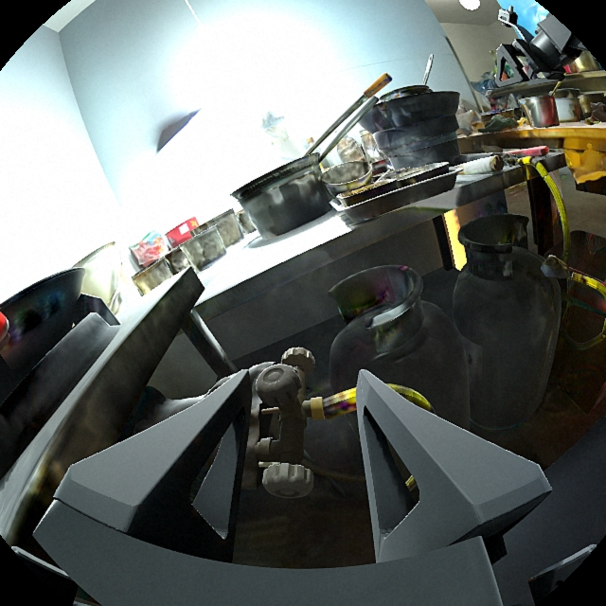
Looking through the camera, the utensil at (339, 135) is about 0.57 metres away.
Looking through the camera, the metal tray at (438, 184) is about 0.37 metres away.
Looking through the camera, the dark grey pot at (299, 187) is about 0.58 metres away.
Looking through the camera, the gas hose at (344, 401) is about 0.17 metres away.
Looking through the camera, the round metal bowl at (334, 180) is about 0.66 metres away.
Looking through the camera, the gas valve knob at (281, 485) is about 0.11 metres away.
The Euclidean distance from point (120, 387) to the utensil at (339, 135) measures 0.67 metres.
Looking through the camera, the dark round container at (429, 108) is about 0.48 metres away.
